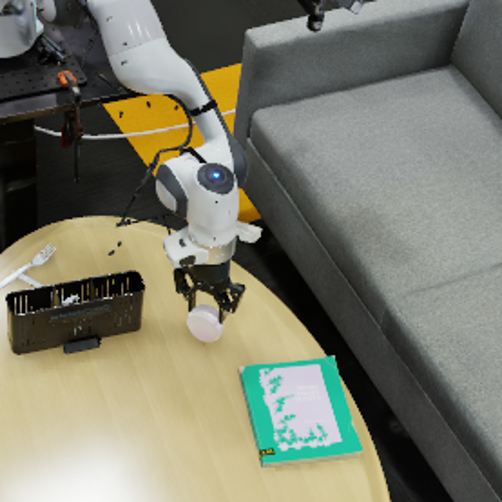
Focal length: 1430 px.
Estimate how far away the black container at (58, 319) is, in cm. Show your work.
Actual size: about 25.9 cm
Edge pixels: (7, 320), (143, 295)
Size in the image = sqrt((143 - 7)^2 + (320 - 295)^2) = 138 px
Depth = focal length * actual size / size in the image = 1430 * 25.9 / 138 = 268.4 cm
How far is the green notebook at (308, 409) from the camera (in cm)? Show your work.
Actual size: about 19.4 cm
Edge pixels: (250, 423), (345, 401)
Size in the image = sqrt((345 - 250)^2 + (423 - 401)^2) = 98 px
Depth = focal length * actual size / size in the image = 1430 * 19.4 / 98 = 283.1 cm
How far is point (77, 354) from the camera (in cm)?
273.9
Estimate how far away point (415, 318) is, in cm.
306.6
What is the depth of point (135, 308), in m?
2.75
